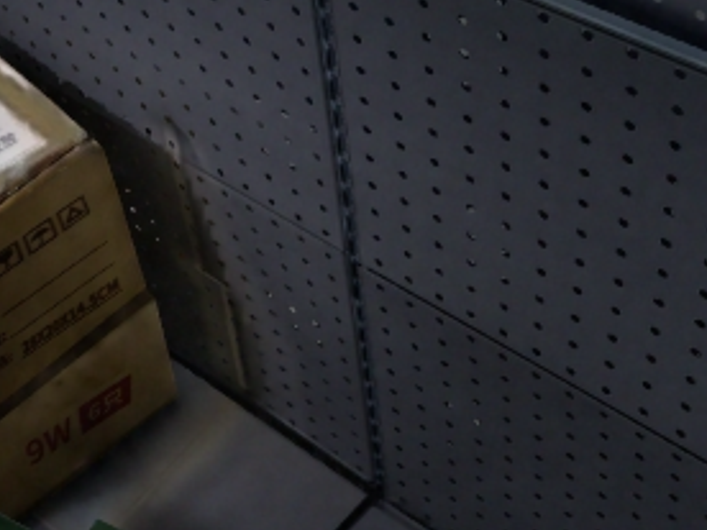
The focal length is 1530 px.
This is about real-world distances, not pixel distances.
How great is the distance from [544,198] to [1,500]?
22.62 inches

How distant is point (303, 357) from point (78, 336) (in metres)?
0.179

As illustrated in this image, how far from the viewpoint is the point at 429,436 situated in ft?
3.839

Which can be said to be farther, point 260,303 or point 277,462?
point 277,462

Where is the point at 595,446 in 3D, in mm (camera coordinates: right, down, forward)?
(154, 117, 1021)

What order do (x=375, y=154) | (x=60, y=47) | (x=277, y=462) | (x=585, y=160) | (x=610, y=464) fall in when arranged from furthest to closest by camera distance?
(x=277, y=462)
(x=60, y=47)
(x=610, y=464)
(x=375, y=154)
(x=585, y=160)

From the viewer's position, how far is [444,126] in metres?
0.895

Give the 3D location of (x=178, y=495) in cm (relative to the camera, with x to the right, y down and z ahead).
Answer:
(-14.7, 19.3, 128.6)

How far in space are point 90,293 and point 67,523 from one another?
0.222 m

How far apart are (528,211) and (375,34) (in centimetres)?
13.5

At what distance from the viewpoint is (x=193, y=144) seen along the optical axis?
1.108m

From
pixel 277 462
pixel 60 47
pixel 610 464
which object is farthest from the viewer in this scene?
pixel 277 462

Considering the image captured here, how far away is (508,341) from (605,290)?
0.371 ft

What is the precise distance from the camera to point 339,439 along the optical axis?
128.1 centimetres

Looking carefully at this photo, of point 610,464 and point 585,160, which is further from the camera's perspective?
point 610,464

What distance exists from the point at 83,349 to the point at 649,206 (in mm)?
533

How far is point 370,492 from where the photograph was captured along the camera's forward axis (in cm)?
130.8

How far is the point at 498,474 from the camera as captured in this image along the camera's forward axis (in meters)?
1.140

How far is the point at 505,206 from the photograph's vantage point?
90.9 cm

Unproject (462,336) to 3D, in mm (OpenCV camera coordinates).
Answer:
(71, 47, 1034)

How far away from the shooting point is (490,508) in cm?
118.2

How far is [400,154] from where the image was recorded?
3.091ft

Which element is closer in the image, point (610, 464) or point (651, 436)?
point (651, 436)
